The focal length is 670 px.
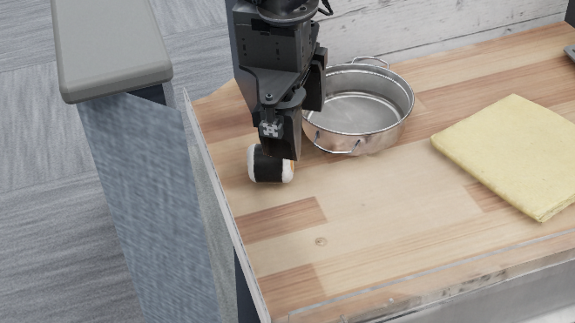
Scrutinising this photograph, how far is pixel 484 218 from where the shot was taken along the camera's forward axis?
0.500m

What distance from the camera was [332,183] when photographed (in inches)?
21.03

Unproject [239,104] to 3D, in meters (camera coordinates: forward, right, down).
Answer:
(0.617, -0.045, -0.053)

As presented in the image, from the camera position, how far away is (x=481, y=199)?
0.514m

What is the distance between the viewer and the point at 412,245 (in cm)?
48.4

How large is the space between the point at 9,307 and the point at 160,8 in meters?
1.086

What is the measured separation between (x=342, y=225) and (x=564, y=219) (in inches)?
6.19

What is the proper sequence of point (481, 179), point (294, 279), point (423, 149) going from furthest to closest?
point (423, 149) > point (481, 179) > point (294, 279)

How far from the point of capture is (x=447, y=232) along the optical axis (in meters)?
0.491

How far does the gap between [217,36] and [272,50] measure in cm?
143.7

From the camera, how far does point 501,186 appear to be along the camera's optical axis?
51.0 centimetres

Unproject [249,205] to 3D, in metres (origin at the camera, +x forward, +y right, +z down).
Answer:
(0.521, -0.030, 0.034)

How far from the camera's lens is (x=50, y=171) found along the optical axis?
146.0cm

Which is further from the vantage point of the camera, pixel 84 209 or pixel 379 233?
pixel 84 209

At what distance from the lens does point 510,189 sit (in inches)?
19.99

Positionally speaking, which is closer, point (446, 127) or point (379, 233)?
point (379, 233)

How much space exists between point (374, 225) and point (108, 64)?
0.293m
